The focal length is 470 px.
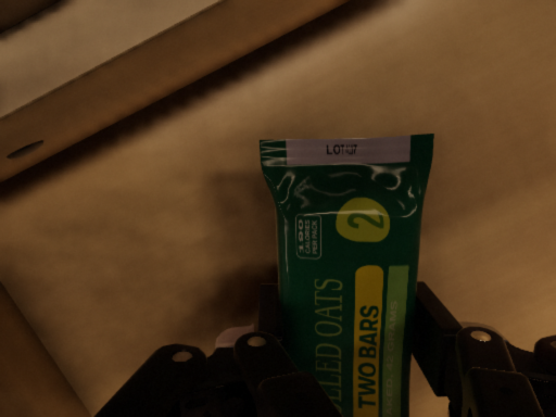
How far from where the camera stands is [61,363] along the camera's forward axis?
192 millimetres

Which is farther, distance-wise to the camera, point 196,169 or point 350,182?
point 196,169

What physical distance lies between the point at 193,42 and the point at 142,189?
88 mm

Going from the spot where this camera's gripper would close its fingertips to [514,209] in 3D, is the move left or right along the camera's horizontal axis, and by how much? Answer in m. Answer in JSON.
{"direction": "right", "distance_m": 0.069}

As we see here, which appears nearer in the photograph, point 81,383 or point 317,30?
point 317,30

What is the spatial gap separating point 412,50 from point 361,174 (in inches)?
2.28

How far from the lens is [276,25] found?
13.5cm

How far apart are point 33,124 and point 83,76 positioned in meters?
0.03

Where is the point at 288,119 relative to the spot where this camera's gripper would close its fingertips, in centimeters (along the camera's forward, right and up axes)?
(0.2, -1.8, 6.8)

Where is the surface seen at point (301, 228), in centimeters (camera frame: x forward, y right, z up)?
(13.8, 0.7, -0.6)

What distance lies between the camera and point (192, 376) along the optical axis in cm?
10.8

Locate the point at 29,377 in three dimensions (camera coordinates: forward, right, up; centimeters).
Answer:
(17.5, -9.3, -6.3)

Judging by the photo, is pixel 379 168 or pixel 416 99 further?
pixel 416 99

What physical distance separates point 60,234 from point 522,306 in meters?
0.19

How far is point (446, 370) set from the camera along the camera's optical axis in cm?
13.2

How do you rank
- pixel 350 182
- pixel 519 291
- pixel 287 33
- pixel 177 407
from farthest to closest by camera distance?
pixel 519 291 → pixel 287 33 → pixel 350 182 → pixel 177 407

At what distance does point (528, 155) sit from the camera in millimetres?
177

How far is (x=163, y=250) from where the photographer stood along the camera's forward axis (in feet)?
0.60

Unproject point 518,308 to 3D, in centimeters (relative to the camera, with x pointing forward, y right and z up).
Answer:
(19.1, 9.8, -4.1)

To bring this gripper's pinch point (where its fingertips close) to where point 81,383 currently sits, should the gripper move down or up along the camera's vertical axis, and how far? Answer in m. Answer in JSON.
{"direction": "down", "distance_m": 0.038}

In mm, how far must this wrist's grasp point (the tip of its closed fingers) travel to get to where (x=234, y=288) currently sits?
43

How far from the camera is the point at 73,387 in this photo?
0.20 meters

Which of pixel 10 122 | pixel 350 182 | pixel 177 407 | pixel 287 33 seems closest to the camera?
pixel 10 122

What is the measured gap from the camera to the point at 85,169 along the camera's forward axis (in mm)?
175

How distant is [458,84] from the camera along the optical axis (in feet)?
0.56

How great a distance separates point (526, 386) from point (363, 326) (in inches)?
2.24

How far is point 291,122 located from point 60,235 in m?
0.10
